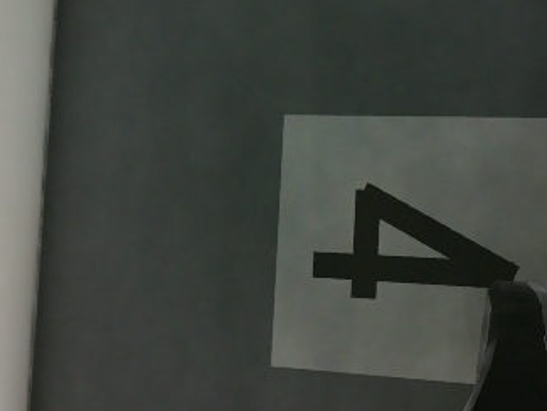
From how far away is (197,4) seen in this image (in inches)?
7.35

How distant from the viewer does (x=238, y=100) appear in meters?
0.183

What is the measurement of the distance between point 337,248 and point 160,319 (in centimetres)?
3.6

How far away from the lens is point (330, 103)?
6.96 inches

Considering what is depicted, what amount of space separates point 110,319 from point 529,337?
10.3 cm

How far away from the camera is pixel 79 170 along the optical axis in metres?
0.193

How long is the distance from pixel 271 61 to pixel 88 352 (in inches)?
2.49

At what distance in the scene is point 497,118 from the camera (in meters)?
0.167

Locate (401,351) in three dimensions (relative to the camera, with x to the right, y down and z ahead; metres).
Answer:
(0.021, 0.024, 0.170)

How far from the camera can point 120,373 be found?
188mm

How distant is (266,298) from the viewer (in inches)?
7.05

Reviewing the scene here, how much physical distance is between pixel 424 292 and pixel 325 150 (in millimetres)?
30

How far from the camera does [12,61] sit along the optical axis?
186 millimetres

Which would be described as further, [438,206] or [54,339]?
[54,339]

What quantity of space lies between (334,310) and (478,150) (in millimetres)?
37

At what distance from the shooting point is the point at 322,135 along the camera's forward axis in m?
0.177

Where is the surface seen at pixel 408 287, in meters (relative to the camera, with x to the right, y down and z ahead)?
(0.023, 0.014, 0.171)

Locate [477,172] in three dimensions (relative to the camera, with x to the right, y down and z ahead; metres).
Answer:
(0.034, -0.005, 0.168)

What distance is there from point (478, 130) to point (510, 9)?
2.1 cm
